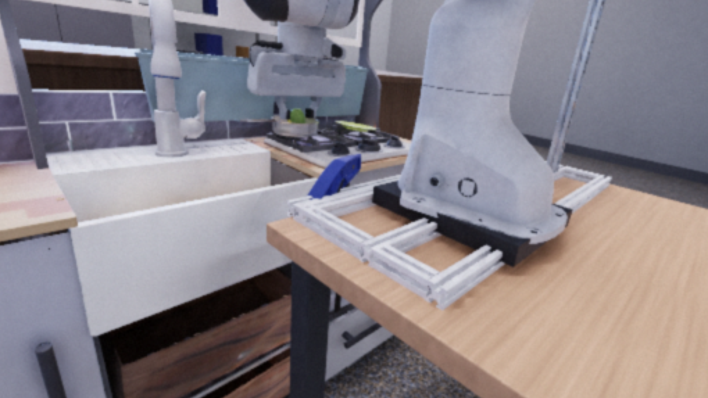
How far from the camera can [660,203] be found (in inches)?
24.06

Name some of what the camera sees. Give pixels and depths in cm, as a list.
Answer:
- tap lever (197, 126): 65.6 cm
- silver pot (300, 131): 71.3 cm
- tap spout (160, 27): 48.5 cm

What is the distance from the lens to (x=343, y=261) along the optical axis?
1.183 ft

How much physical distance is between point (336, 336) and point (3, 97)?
679 mm

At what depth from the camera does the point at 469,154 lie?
0.39 metres

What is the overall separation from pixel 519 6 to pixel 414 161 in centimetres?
20.6

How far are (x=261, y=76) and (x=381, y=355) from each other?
730 millimetres

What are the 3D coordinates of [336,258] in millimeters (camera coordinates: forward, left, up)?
(365, 15, -60)

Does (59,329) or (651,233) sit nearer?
(59,329)

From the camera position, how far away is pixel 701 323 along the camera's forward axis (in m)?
0.30

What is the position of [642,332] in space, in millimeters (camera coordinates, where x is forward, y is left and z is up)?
(283, -242, -112)

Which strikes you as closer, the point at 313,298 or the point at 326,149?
the point at 313,298

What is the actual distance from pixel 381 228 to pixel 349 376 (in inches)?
23.34

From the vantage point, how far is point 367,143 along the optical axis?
743 millimetres

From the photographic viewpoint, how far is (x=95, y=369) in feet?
1.59

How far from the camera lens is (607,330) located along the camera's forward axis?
0.28 metres

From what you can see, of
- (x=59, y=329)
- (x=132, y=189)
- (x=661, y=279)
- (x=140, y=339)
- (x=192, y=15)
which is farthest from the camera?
(x=140, y=339)

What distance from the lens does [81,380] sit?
0.48m
